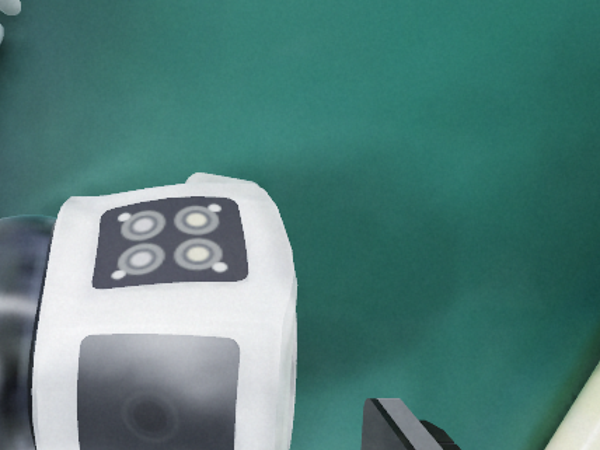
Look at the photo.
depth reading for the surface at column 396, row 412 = 135 mm
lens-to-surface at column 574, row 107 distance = 327 mm
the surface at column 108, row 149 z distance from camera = 285 mm
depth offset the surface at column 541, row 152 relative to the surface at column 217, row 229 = 160 mm
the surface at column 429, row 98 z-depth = 312 mm
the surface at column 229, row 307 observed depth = 148 mm
